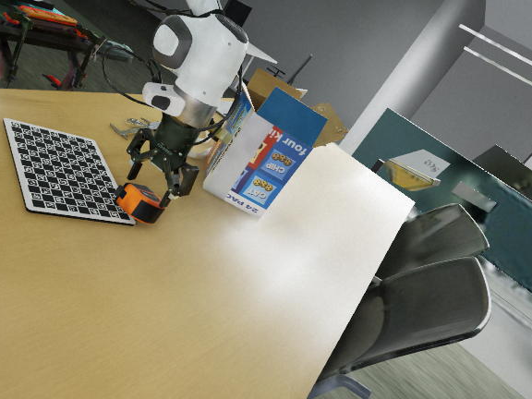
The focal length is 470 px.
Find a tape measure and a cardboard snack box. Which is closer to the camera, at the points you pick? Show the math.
Tape measure: pixel (130, 194), depth ~ 86.7 cm
Cardboard snack box: pixel (261, 130), depth ~ 109.1 cm
Compare the depths: 86.7 < 109.1
Closer: tape measure
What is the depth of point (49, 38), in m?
1.239
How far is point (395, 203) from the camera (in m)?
2.083
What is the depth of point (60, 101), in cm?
117.1
